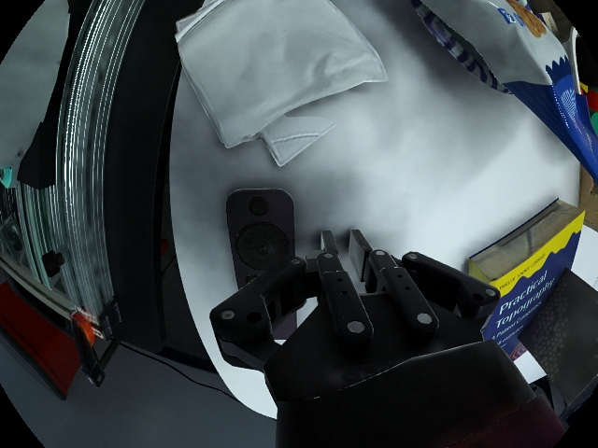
What's the camera depth reading for the white napkin at pixel x=245, y=89, in centimetres? Leave out the unit.
12.4
What's the camera depth reading for the blue snack bag at pixel x=491, y=46, in centimetres? Leave out the unit.
6.4
What's the camera depth reading for the silver tissue box at pixel x=542, y=326, in centimetres? Leave out the unit.
15.2
What's the camera depth reading for the spot at x=126, y=86, in centimetres? Leave out the unit.
12.0
